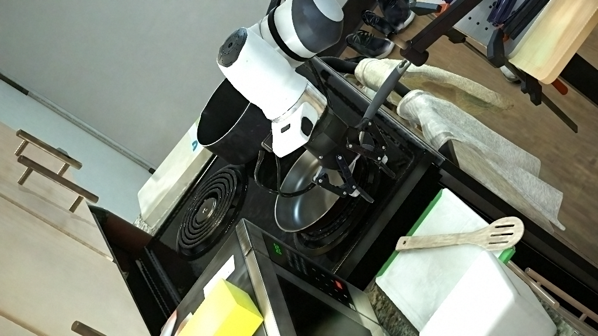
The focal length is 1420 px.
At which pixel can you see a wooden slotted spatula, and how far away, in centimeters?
[480, 237], 224.7 centimeters

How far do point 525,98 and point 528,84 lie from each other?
4.385 ft

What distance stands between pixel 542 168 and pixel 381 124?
126.1 cm

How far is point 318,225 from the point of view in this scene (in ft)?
8.222

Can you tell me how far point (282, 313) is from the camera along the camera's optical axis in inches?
82.12

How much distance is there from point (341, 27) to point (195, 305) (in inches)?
19.79

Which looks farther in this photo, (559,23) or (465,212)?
(559,23)

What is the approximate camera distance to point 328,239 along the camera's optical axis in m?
2.616

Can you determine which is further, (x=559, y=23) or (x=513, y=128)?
(x=513, y=128)

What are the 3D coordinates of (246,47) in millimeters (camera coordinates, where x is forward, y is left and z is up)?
(2175, 80, 185)

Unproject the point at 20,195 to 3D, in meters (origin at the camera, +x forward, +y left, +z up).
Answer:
(1.838, 0.362, -0.035)

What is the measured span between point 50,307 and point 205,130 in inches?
60.46

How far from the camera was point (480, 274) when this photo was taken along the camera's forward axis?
6.702 ft

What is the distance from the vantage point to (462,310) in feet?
6.663

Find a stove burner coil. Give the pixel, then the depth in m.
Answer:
(204, 217), 2.966 m

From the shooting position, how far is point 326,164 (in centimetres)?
227.8

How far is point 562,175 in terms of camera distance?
12.040 feet

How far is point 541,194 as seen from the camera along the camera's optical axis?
2612 millimetres

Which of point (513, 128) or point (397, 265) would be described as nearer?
point (397, 265)

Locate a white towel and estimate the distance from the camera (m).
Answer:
(501, 161), 2.596 m
